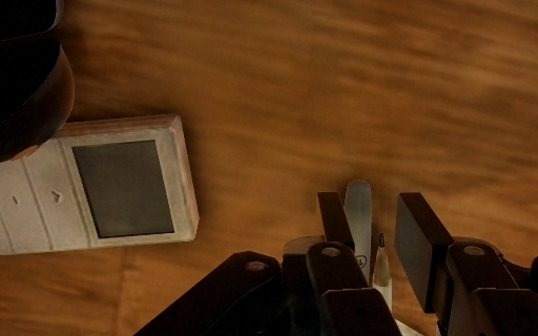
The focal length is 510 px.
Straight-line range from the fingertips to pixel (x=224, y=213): 2.1 inches.
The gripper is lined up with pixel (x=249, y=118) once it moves 1.6 inches left and 1.2 inches up.
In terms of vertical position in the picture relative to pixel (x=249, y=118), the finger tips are further down.
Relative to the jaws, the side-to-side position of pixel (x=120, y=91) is 3.3 inches left.
